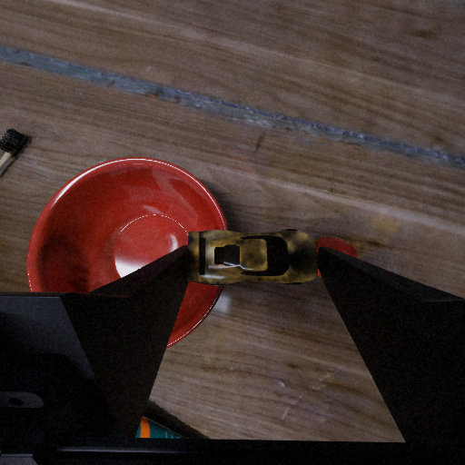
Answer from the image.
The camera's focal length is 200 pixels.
the move, not forward, that aims the claw at the wooden toothbrush seen at (11, 149)? -> The move is 26.2 cm left and 5.3 cm up.
7 cm forward along the gripper axis — would that still leave it short of the wooden toothbrush seen at (11, 149)? True or false? -> True.
